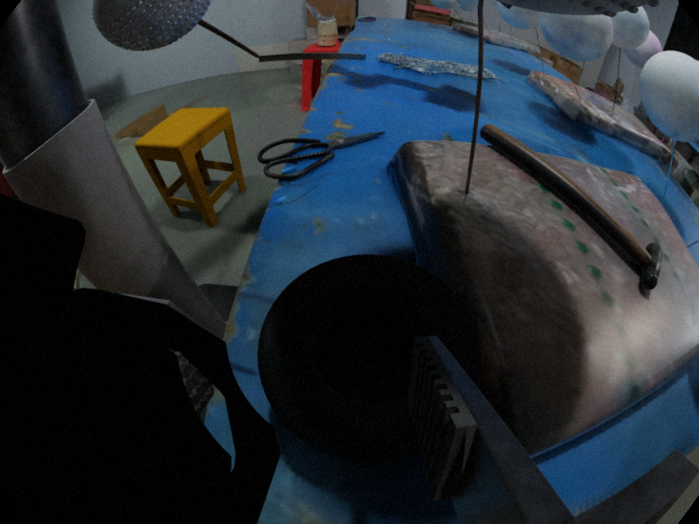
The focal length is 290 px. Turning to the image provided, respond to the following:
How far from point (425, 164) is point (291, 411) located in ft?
0.860

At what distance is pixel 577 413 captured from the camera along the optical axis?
12.9 centimetres

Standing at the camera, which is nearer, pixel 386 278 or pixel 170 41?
pixel 386 278

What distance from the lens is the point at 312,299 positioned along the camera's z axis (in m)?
0.155

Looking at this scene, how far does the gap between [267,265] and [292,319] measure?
0.129m

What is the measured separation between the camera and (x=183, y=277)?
543 millimetres

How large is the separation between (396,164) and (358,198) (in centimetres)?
6.5

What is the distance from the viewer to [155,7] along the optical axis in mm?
210

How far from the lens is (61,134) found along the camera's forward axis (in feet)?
0.657

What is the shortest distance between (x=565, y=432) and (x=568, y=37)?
742 millimetres

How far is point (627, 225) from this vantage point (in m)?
0.247

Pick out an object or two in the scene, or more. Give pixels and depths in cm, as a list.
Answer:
- yellow stool (201, 127): 94.5 cm
- black scissors (338, 143): 38.4 cm
- hammer (569, 192): 24.7 cm
- mottled block (598, 117): 54.4 cm
- long thin bar (313, 55): 69.9 cm
- white ball (580, 37): 34.8 cm

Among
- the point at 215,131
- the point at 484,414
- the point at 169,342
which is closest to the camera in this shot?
the point at 169,342

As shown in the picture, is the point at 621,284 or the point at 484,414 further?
the point at 621,284

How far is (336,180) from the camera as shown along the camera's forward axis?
343 millimetres

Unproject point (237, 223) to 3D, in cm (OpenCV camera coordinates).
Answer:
(-51.8, -17.8, 126.1)

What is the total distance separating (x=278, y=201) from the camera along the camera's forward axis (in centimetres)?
31.8

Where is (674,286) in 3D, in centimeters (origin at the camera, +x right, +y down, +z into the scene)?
(39.6, 3.0, 18.9)
